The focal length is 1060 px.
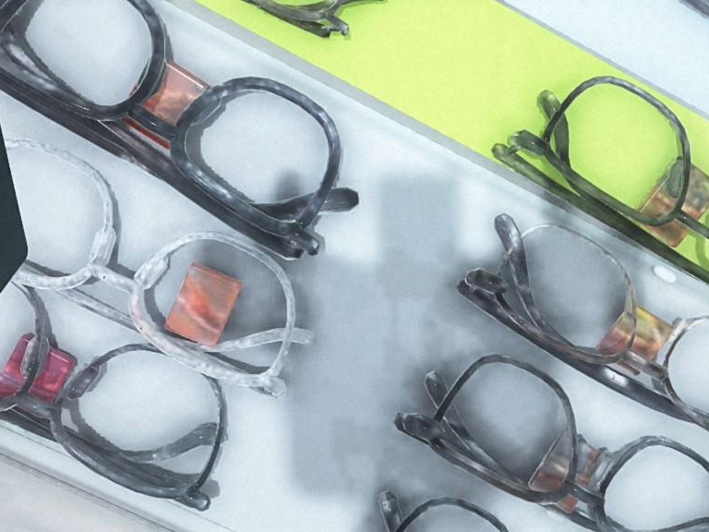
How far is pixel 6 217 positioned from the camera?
0.096 meters

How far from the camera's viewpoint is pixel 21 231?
100mm

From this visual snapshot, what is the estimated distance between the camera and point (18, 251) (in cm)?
9.9

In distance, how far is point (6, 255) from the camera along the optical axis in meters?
0.096

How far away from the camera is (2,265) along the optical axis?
0.311 ft

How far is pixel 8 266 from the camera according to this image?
0.096m

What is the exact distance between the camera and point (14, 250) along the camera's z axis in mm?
98

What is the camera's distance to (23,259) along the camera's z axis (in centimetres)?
10.0

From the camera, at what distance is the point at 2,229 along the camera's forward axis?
0.312ft
